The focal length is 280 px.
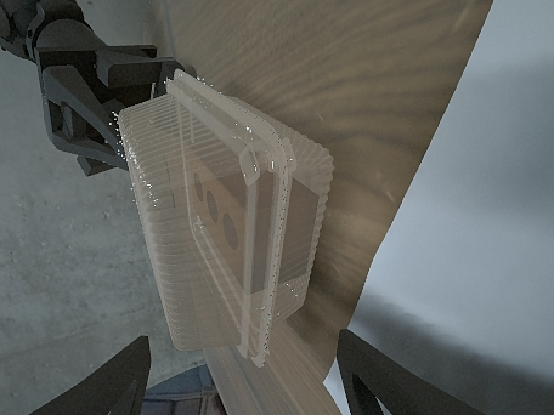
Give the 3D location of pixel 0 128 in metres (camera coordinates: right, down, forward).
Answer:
(-0.459, -0.132, 0.409)

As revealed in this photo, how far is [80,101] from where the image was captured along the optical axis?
17.5cm

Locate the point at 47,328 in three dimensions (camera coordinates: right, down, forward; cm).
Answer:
(-46.7, 24.5, 51.0)

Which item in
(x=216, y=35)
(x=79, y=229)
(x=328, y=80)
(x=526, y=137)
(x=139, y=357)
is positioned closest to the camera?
(x=526, y=137)

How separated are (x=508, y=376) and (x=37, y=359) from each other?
74.9 cm

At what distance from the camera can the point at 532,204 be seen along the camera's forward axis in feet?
0.24

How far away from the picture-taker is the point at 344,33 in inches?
4.38

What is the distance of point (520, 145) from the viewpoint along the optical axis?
72 millimetres

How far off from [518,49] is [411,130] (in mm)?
32

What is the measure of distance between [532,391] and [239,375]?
379 millimetres

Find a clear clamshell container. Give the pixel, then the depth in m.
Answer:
(213, 249), 0.110 m

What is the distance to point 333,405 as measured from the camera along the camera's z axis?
180mm

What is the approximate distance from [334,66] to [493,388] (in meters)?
0.12

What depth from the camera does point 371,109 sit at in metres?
0.11

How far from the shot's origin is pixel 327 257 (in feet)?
0.50

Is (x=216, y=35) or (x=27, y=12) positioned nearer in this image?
(x=216, y=35)

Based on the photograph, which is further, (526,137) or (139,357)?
(139,357)

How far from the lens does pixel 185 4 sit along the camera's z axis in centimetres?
25.3
